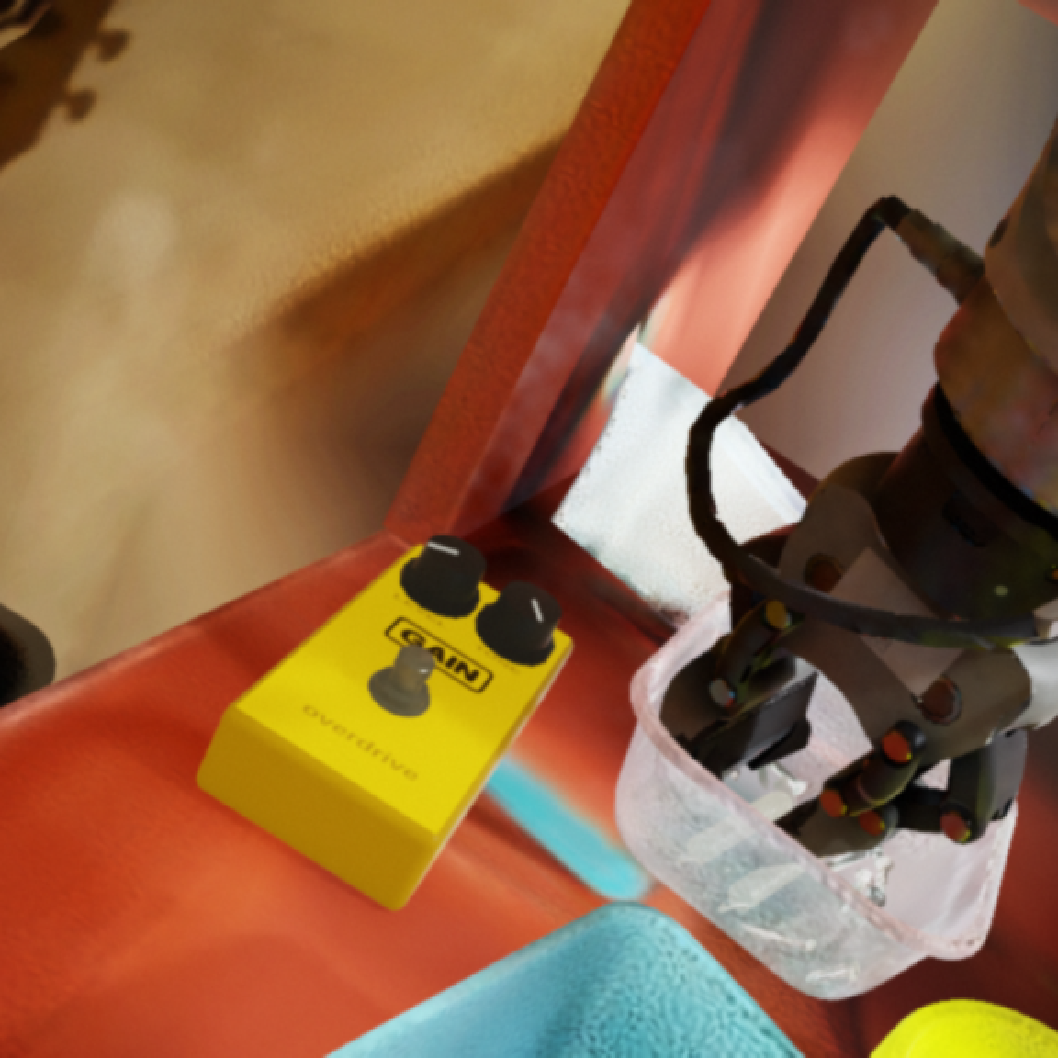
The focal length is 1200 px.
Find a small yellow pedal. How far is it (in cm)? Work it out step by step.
Location: (337, 728)
Edges: (303, 643), (495, 771)
Size in the image = sqrt((495 - 303)^2 + (771 - 643)^2) = 231 px
Real size ≈ 5.9 cm
Depth = focal length * real size / size in the image = 1200 * 5.9 / 231 = 30.6 cm
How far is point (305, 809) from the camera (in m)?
0.279
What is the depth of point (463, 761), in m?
0.299
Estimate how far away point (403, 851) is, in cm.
27.6
